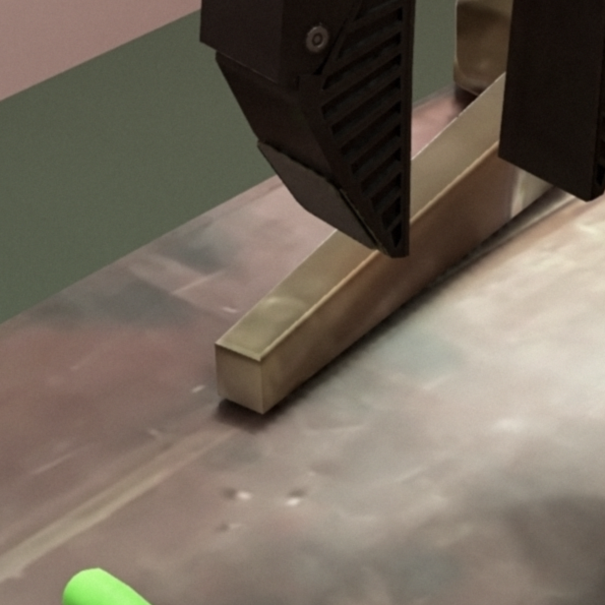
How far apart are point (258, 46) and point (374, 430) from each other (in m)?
0.134

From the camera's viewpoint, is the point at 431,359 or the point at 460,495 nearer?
the point at 460,495

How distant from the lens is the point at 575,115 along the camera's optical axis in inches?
16.29

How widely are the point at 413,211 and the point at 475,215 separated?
28 mm

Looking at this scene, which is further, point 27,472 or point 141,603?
point 27,472

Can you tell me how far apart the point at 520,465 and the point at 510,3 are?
17.1cm

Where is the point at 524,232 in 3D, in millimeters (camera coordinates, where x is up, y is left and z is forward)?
(18, -58, 545)

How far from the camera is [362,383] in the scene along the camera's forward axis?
49.0 cm

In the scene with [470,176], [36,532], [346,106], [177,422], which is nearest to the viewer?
[346,106]

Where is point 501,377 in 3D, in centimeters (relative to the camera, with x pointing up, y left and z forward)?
(-1.7, -4.6, 48.8)

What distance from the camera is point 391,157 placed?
0.383 meters

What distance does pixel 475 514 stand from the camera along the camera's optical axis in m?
0.444

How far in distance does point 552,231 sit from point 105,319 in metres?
0.118

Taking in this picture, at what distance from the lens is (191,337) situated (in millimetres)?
511

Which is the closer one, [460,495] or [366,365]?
[460,495]

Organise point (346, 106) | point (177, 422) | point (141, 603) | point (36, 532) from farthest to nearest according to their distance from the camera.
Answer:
point (177, 422), point (36, 532), point (141, 603), point (346, 106)

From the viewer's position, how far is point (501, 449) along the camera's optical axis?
464 millimetres

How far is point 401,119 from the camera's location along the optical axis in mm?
380

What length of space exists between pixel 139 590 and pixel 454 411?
9.0cm

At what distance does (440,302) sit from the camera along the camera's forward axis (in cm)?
51.8

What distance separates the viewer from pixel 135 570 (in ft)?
1.428

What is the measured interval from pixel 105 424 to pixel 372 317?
7.1cm

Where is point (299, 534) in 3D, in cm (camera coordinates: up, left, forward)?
(-4.9, 0.1, 44.2)
